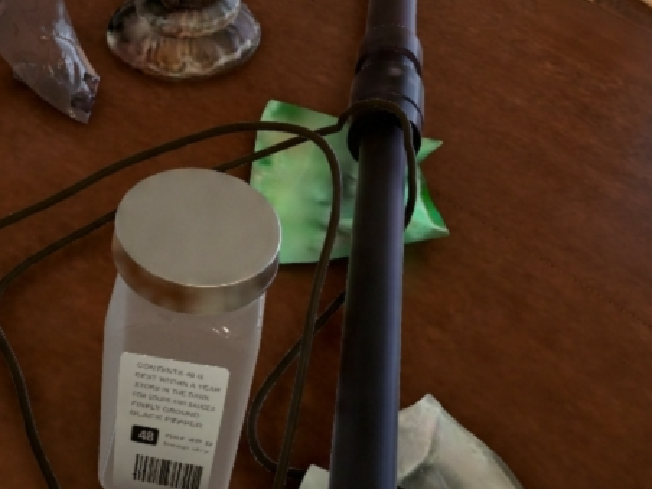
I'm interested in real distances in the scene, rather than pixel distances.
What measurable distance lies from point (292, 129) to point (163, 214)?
9.3cm

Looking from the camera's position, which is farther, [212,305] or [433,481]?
[433,481]

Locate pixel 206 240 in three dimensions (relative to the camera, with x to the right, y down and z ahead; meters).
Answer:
(-0.031, -0.001, 0.258)

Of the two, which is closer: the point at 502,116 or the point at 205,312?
the point at 205,312

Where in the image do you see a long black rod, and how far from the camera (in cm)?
(374, 300), 32.6 cm

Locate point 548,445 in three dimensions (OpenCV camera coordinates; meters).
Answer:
(0.081, 0.073, 0.368)

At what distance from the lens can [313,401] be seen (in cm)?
36.2

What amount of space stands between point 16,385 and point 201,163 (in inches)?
5.59

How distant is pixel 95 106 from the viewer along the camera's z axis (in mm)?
455

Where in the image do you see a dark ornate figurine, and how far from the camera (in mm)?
(205,18), 476 mm

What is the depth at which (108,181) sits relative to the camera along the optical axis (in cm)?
42.2

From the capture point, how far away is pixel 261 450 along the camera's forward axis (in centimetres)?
33.1

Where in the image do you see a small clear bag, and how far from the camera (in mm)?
(32, 29), 429 mm

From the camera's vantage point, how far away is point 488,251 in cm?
43.4

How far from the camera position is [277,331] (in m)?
0.38

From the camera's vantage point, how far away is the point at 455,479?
13.08 inches

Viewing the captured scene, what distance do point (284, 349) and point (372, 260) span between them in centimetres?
5.8

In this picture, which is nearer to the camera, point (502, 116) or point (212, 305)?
point (212, 305)

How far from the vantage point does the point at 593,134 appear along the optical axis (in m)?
0.51

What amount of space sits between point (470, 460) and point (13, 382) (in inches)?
6.24
